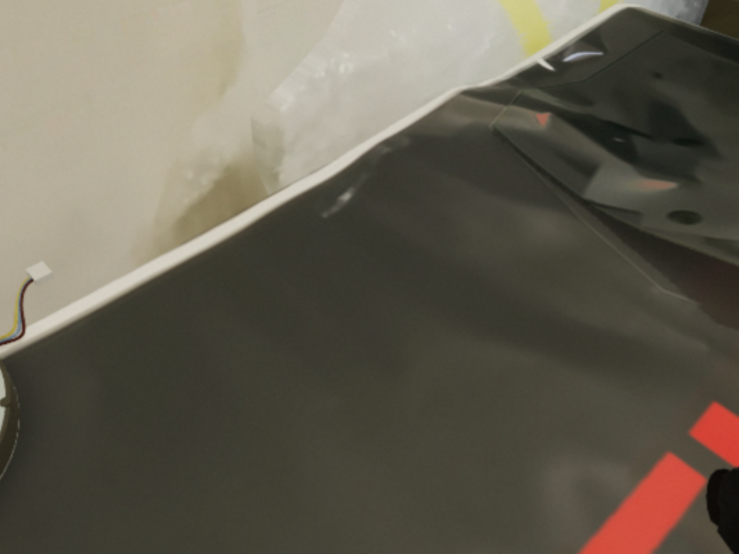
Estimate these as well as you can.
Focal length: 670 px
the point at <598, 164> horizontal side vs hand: right
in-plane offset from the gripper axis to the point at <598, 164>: right by 11.7 cm; up by 3.5 cm
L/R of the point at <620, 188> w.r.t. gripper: right
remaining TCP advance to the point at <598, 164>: 17.5 cm
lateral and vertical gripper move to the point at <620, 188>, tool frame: right by 12.0 cm; up by 2.6 cm
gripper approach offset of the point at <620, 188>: 16.2 cm
